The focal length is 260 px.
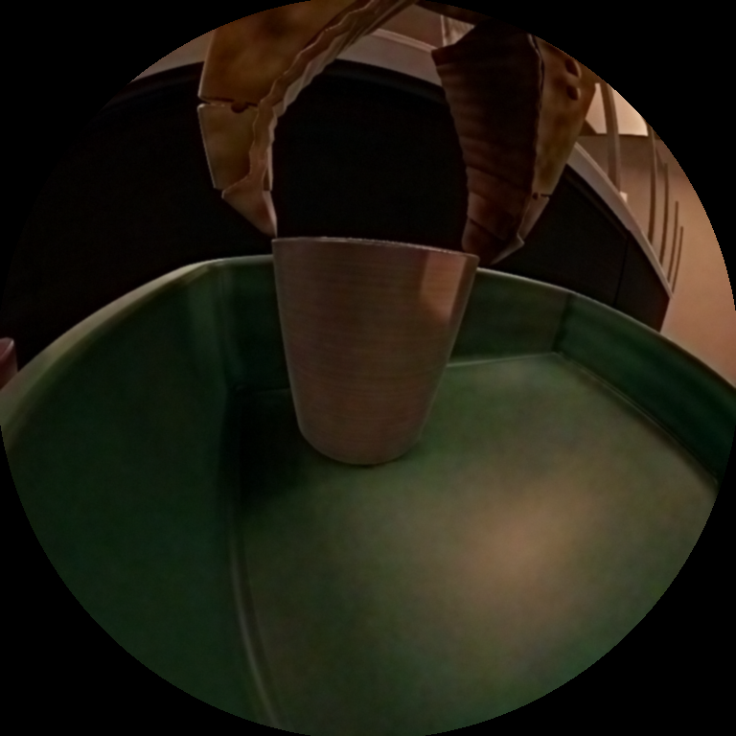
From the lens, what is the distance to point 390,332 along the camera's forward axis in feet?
0.208

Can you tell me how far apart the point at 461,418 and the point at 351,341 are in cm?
8.5

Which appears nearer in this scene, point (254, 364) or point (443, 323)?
point (443, 323)

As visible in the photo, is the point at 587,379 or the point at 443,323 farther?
the point at 587,379

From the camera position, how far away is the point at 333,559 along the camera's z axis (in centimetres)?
6.0

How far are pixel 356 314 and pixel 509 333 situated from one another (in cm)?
17.6

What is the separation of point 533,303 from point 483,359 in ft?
0.230

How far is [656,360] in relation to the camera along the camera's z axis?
0.119 m

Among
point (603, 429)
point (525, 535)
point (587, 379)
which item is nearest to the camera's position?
point (525, 535)

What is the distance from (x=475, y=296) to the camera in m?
0.160

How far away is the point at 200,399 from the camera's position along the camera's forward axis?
73 millimetres

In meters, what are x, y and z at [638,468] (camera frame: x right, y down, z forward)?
(0.161, 0.060, 0.082)

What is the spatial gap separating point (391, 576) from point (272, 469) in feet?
0.189

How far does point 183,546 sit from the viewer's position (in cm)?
3.4

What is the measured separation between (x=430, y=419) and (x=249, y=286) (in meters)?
0.110

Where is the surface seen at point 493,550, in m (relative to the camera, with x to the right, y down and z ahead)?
(0.041, 0.060, 0.062)

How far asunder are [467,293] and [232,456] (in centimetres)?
10.4

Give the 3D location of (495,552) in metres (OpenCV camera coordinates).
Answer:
(0.042, 0.060, 0.061)

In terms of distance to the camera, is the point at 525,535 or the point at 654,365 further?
the point at 654,365

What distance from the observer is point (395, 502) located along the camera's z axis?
80 mm

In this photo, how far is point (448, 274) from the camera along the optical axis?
2.32 inches

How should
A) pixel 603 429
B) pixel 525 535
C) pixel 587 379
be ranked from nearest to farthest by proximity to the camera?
1. pixel 525 535
2. pixel 603 429
3. pixel 587 379

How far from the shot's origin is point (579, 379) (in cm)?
17.8
